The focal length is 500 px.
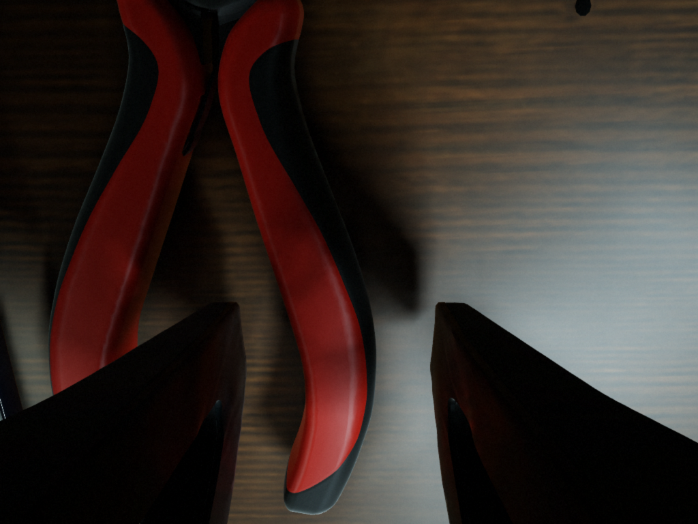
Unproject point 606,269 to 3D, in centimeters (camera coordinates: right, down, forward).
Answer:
(4.2, 0.1, 8.3)

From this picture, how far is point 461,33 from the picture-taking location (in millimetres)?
68

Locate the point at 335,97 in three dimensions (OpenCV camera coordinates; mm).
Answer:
(-2, -23, 72)

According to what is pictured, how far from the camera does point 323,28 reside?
0.068m

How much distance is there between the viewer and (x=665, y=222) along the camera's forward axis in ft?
0.262

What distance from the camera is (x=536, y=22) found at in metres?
0.068

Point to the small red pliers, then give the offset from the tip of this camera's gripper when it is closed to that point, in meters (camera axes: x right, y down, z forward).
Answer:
(311, 295), offset (-0.003, -0.008, -0.007)

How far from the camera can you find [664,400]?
0.311ft

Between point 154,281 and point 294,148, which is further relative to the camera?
point 154,281

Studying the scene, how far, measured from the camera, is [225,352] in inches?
2.63

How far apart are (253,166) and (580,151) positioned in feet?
0.158

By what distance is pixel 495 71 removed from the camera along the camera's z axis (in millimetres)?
70

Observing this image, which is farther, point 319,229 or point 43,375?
point 43,375

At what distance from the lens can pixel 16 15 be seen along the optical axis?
6.7 cm

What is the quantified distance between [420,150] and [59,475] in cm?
6.0

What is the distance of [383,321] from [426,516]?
0.050 meters
